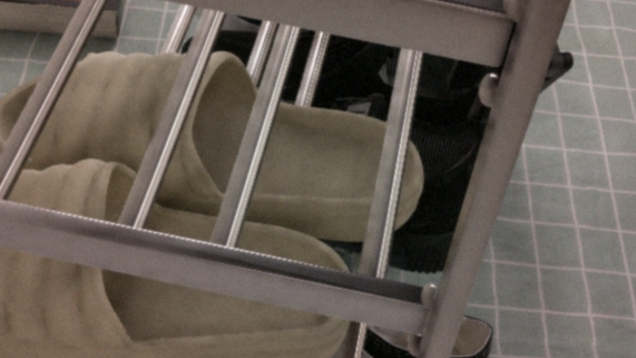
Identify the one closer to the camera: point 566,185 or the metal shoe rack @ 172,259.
metal shoe rack @ 172,259

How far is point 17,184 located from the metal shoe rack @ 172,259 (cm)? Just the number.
16.7

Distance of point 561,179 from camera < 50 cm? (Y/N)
N

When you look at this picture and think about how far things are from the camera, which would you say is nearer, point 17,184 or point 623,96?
point 17,184

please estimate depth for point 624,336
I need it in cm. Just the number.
86.1

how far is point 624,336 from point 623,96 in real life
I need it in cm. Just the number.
29.4

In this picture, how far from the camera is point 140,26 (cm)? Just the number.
105.5

